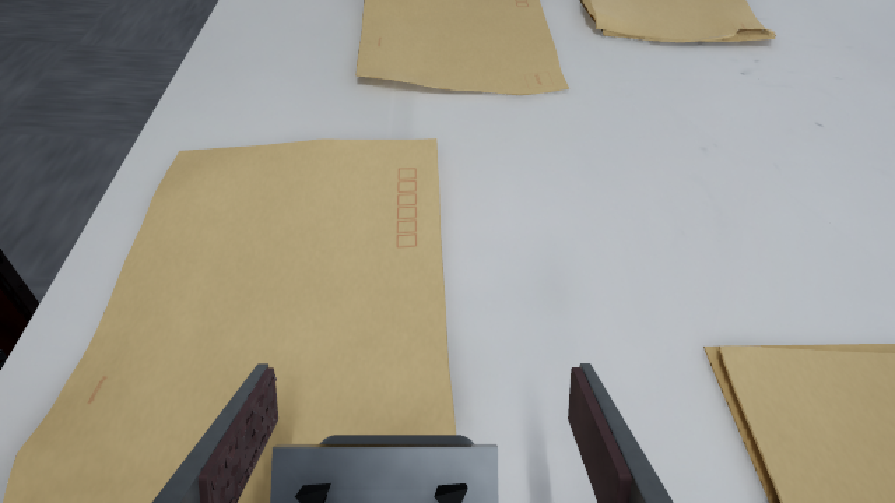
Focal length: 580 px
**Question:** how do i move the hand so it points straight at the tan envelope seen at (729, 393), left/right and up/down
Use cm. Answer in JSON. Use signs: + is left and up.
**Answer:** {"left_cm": -13.6, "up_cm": -3.9}

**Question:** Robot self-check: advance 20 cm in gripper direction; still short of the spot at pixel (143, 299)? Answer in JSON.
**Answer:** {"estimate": false}

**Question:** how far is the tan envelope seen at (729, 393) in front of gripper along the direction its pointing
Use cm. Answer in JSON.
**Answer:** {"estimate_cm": 6.8}

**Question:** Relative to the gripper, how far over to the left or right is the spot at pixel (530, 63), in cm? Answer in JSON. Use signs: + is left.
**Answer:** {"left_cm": -7.3}

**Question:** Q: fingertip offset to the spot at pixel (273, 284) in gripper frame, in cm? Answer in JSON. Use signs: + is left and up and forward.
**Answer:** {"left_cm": 7.8, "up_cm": 0.1, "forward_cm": 10.3}

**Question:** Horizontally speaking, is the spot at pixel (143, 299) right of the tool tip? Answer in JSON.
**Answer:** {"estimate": false}

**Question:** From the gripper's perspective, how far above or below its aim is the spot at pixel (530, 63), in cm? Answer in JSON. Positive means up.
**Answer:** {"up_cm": 11.1}

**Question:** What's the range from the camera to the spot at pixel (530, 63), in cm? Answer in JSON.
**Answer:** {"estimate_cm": 46.0}

